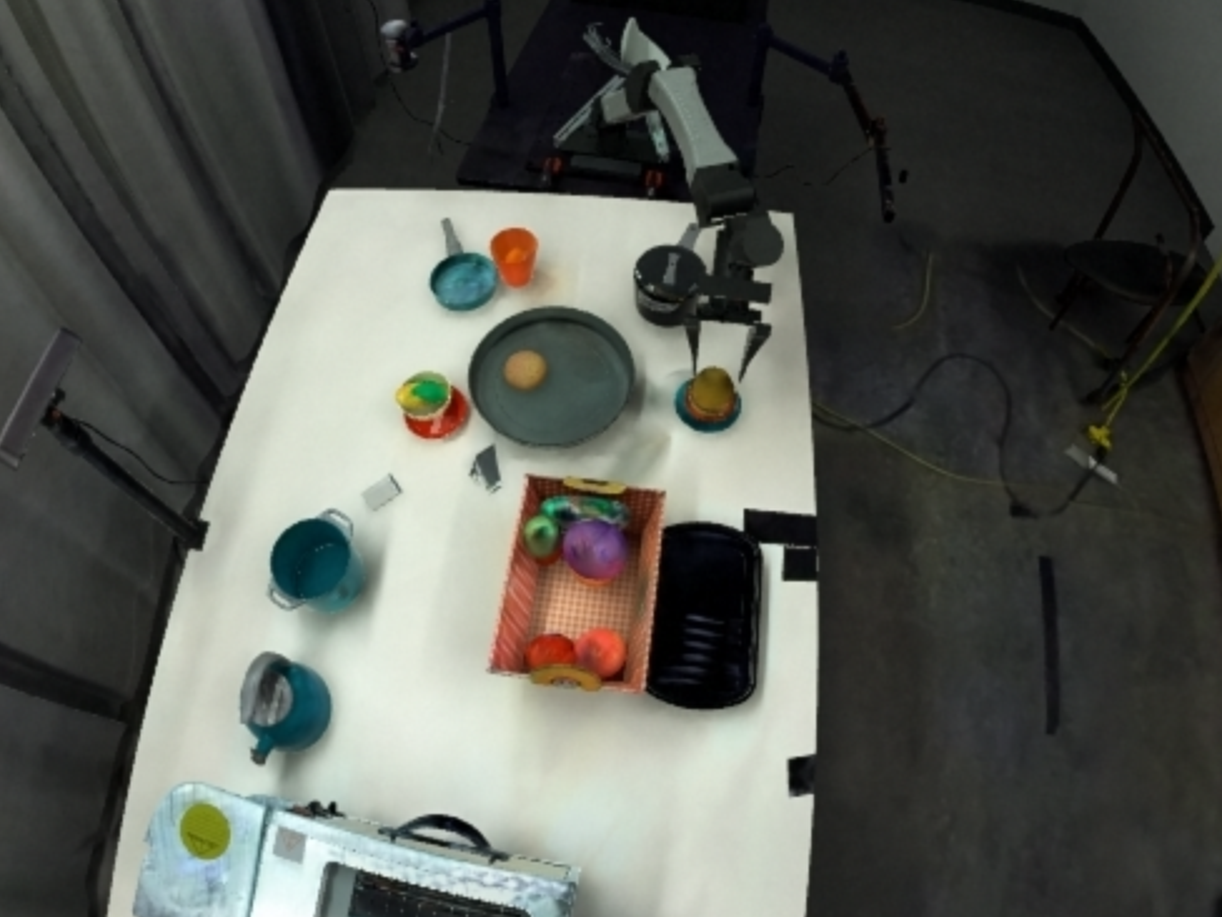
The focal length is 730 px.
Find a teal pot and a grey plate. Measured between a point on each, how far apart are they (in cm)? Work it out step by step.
Teal pot: at (324, 585), depth ≈ 95.6 cm
Grey plate: at (569, 414), depth ≈ 107.9 cm
Offset in the image plane ≈ 41.4 cm
Depth offset = 107.9 − 95.6 = 12.3 cm
Straight-line distance = √(offset in the image plane² + depth offset²) = √(41.4² + 12.3²) = 43.2 cm
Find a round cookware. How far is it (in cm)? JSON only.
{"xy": [669, 261], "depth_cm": 110.7}
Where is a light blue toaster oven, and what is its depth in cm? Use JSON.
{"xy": [256, 873], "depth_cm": 58.5}
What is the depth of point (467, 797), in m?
0.81
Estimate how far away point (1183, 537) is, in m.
1.67
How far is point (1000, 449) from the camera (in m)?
1.86
